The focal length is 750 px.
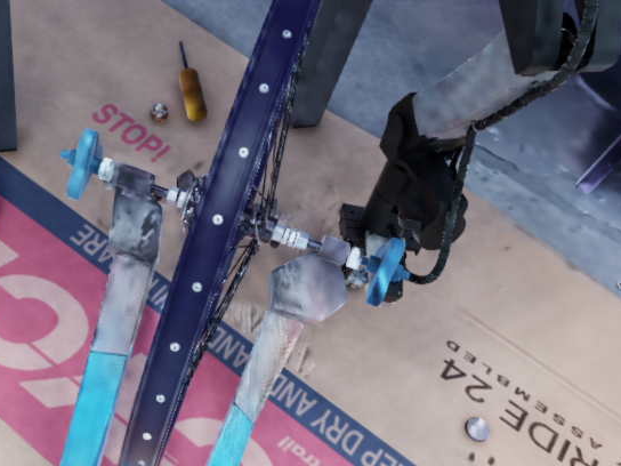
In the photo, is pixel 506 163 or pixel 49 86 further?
pixel 506 163

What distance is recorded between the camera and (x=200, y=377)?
2.982 feet

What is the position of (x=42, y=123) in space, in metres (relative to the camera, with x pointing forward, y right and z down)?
(1.058, -0.387, -0.158)

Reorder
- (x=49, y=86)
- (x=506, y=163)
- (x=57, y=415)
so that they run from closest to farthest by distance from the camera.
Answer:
(x=57, y=415), (x=49, y=86), (x=506, y=163)

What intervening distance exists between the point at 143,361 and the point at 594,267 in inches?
28.06

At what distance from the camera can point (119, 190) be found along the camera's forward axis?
67.7 centimetres

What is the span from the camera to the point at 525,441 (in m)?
0.985

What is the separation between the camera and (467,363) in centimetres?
103.0

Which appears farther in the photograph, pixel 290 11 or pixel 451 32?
pixel 451 32

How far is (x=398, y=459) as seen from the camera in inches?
36.31

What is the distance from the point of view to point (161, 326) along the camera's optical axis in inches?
17.73

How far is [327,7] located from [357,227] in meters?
0.308

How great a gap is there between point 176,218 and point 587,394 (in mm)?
604

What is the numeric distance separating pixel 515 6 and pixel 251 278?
0.497m

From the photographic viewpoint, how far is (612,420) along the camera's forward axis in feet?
3.408

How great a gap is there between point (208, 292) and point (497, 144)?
95.5cm

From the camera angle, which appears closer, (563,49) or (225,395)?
(563,49)

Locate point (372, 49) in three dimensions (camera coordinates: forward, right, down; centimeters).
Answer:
(136.2, 10.7, -32.3)

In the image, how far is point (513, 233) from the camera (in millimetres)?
1164

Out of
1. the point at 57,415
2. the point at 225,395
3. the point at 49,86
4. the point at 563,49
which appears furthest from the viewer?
the point at 49,86

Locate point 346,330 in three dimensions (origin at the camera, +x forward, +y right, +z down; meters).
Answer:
(1.008, 0.046, 0.130)

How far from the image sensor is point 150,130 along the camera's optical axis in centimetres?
110.7

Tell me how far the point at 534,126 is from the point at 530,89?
677mm
